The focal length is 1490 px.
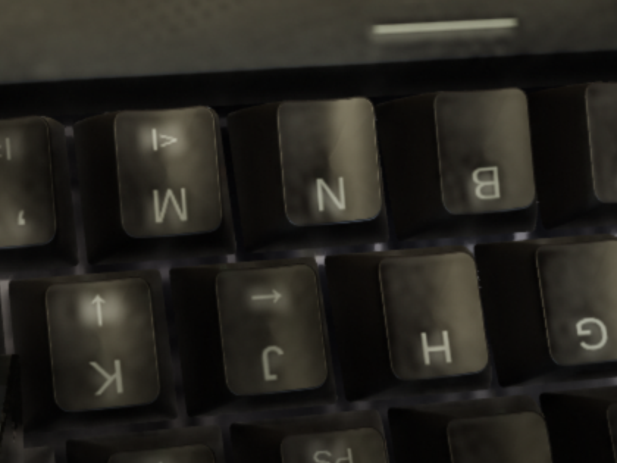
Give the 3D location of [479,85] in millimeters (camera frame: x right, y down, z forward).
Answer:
(21, -18, 191)

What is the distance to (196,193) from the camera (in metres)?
0.170

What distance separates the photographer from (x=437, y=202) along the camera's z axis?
0.177 metres

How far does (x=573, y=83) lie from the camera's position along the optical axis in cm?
19.5

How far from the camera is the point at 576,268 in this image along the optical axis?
17.8cm

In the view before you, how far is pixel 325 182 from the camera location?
6.85 inches

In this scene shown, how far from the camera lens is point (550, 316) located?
175mm

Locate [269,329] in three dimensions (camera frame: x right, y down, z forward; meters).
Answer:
(-0.004, 0.011, 0.167)

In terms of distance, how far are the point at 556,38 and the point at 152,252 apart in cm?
5.6

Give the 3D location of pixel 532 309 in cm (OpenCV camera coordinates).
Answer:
(2.6, 0.9, 17.7)

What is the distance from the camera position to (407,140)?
182 millimetres

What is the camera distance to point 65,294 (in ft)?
0.531

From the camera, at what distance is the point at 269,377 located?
6.55 inches

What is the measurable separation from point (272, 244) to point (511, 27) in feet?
0.131
